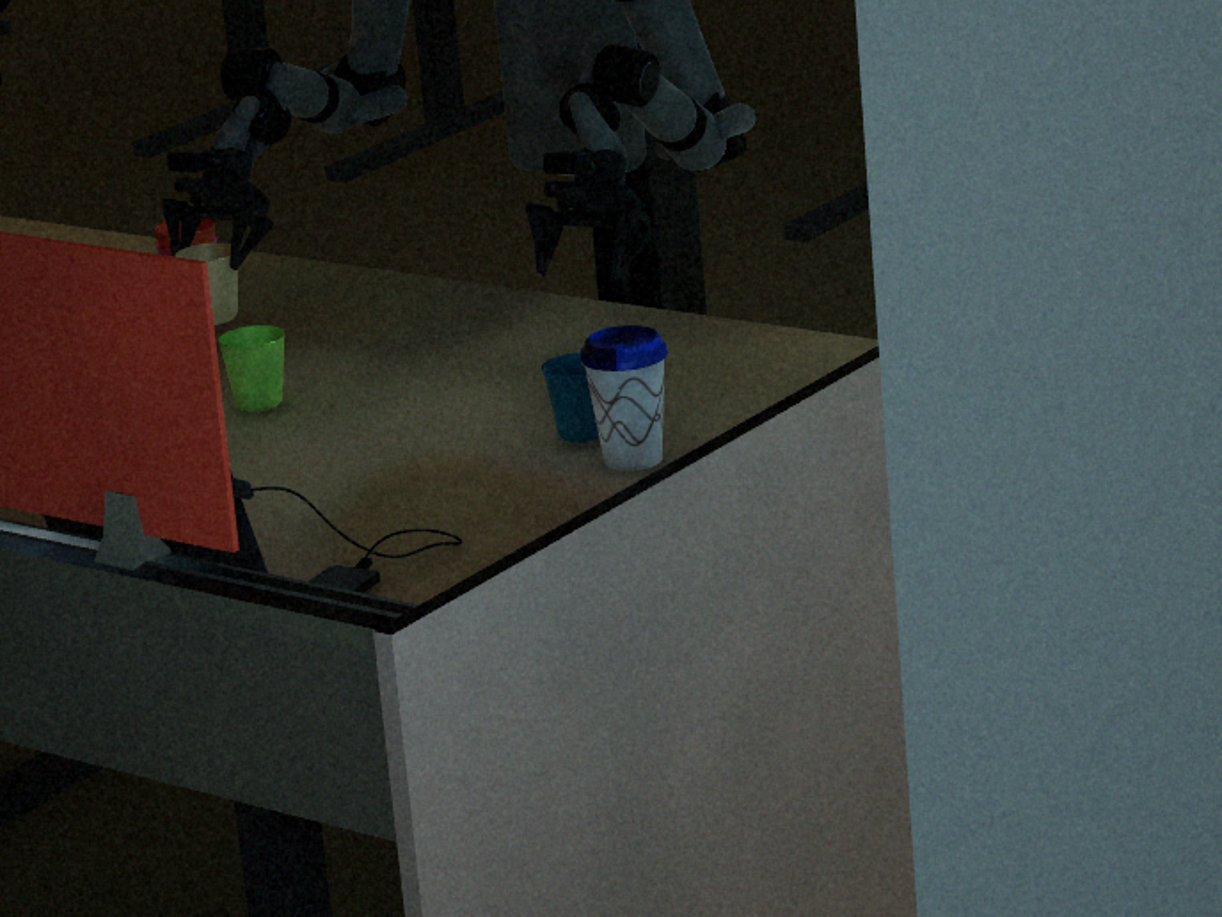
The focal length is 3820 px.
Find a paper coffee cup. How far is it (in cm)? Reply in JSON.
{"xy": [638, 448], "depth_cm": 415.3}
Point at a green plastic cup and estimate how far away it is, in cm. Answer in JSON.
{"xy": [258, 363], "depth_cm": 442.6}
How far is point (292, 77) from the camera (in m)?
4.710
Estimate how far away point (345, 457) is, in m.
4.284
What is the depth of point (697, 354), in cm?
451.0
